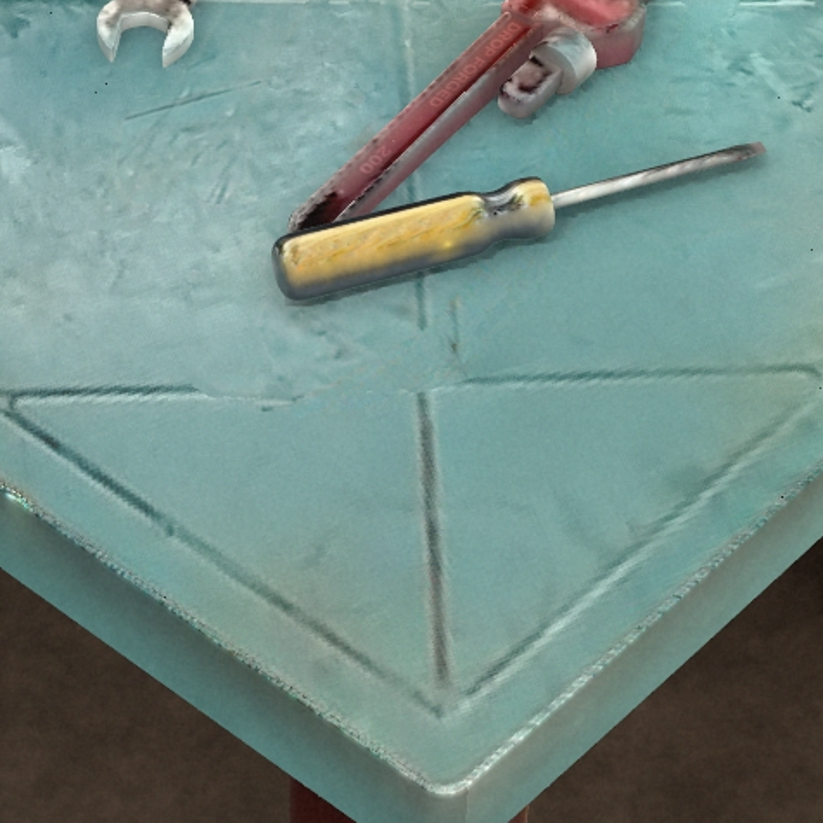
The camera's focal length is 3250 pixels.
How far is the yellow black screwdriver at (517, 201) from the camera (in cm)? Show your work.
Actual size ≈ 1.9 cm
Edge pixels: (512, 181), (527, 240)
Size in the image = √((527 − 512)² + (240 − 181)²) = 61 px
Distance from the camera = focal length × actual size / size in the image = 3250 × 1.9 / 61 = 101.2 cm
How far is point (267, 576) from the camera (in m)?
0.939
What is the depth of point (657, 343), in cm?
101.5
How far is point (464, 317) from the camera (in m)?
1.017
